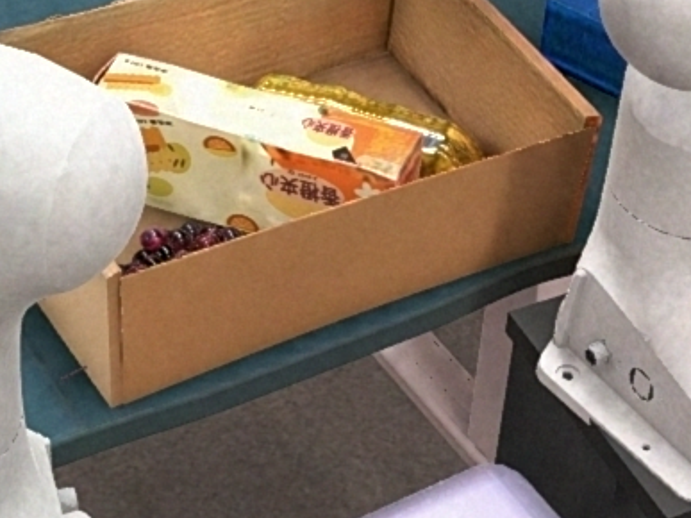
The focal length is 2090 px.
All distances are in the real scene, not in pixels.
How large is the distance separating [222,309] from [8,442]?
25.9 cm

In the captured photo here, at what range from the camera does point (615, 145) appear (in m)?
1.292

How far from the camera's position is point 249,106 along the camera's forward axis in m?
1.443

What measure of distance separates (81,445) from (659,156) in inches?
16.17

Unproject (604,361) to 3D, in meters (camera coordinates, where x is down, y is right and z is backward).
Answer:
(0.066, 0.167, -1.342)

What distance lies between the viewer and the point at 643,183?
1.267m

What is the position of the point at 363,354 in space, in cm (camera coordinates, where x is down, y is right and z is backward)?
(6.5, 1.2, -143.3)

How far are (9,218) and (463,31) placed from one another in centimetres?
65.6

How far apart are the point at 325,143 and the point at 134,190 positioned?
45.9 centimetres

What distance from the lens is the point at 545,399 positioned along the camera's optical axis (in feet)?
4.700

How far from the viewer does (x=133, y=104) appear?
4.712ft

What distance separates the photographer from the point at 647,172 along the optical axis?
126.0 cm

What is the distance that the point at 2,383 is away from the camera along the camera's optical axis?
1.083m

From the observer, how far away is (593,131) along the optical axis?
1.418 m

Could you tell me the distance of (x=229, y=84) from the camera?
57.48 inches

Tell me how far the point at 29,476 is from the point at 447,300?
15.61 inches

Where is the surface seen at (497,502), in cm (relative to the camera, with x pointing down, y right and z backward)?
(14.9, 9.2, -127.0)
